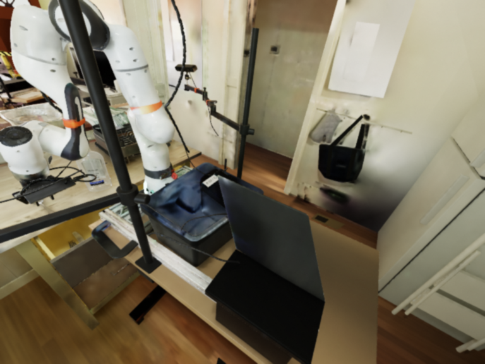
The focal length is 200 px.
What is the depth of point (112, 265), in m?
1.21
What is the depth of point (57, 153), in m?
0.67
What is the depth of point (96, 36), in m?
0.52
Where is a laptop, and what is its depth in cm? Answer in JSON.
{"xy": [285, 272], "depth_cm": 53.9}
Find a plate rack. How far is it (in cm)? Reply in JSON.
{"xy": [136, 150], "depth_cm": 119.3}
